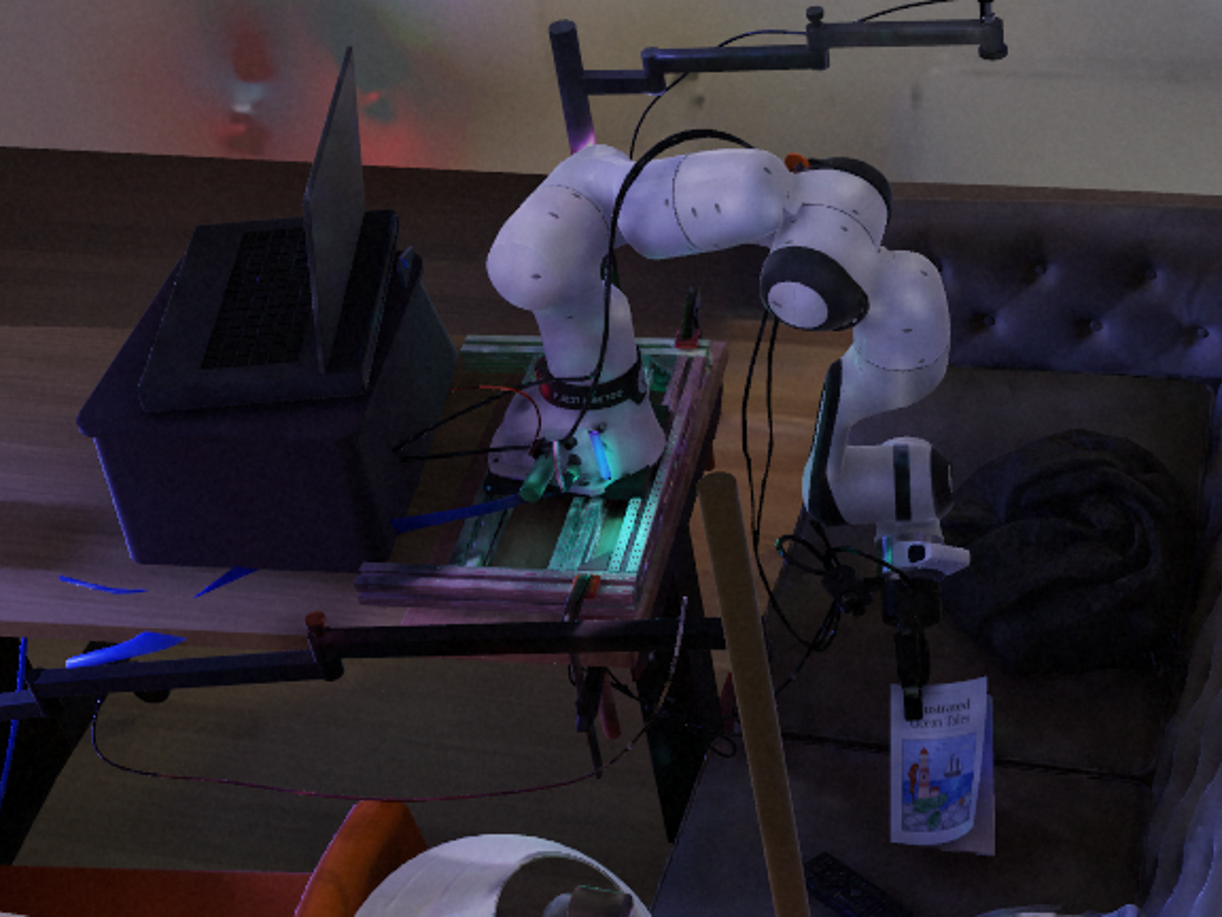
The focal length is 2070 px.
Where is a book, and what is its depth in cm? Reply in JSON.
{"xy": [955, 769], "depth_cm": 248.9}
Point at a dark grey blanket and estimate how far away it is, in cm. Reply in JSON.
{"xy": [1093, 529], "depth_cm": 276.8}
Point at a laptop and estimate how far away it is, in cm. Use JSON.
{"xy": [272, 330], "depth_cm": 252.0}
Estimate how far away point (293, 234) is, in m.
2.69
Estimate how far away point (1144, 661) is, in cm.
275.1
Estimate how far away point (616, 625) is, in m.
2.04
